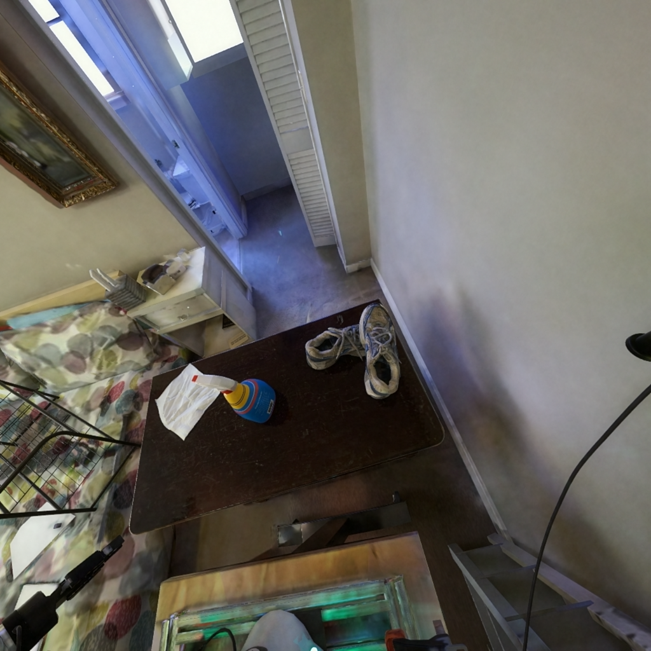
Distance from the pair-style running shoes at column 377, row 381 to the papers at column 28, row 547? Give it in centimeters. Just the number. 177.1
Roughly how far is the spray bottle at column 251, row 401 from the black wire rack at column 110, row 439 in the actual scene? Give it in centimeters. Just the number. 96.2
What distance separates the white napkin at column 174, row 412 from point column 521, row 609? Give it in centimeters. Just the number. 120.9
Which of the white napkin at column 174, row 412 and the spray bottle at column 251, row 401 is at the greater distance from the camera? white napkin
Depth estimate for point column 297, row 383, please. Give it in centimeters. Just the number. 77.0
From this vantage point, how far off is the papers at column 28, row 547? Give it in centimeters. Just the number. 107.9
